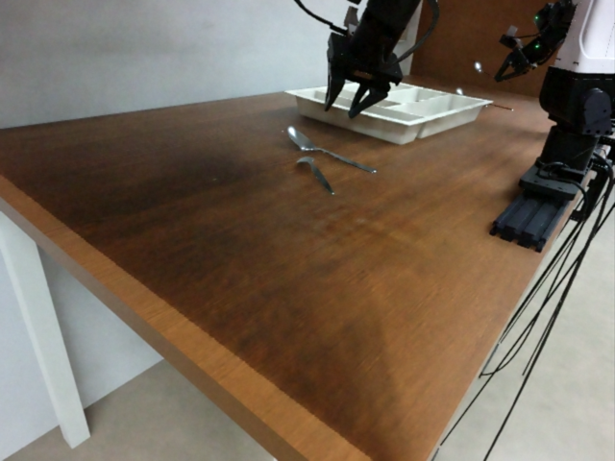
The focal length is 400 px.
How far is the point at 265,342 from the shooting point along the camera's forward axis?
31.1 cm

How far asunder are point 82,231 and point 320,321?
0.274 metres

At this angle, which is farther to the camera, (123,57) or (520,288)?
(123,57)

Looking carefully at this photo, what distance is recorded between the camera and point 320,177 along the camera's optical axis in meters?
0.598

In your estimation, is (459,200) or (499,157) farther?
(499,157)

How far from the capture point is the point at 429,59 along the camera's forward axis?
5.554 ft

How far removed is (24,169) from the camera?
0.551 meters

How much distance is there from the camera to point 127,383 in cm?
113.3

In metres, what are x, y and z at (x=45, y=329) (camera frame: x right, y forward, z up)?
(-0.516, 0.796, -0.196)

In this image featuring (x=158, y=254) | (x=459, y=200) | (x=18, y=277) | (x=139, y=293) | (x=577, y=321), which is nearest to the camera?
(x=139, y=293)

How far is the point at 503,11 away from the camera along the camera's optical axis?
1468mm

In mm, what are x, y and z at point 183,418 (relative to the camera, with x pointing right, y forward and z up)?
(-325, 1056, -491)

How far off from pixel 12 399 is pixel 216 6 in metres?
0.987

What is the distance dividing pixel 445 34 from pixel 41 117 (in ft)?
4.859

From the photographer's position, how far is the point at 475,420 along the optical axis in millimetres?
1127

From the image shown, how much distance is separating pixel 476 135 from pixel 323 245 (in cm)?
65.0

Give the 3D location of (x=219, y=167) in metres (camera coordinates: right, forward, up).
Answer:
(-0.135, 0.618, 0.096)

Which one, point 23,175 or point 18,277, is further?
point 18,277

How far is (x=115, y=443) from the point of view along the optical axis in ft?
3.225

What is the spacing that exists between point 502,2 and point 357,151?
115.6cm

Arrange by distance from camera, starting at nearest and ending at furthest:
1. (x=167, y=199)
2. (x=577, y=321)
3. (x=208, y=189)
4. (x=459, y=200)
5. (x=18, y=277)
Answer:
(x=167, y=199) → (x=208, y=189) → (x=459, y=200) → (x=18, y=277) → (x=577, y=321)

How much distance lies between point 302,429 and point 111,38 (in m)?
0.807

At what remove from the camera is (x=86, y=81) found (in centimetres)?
76.6
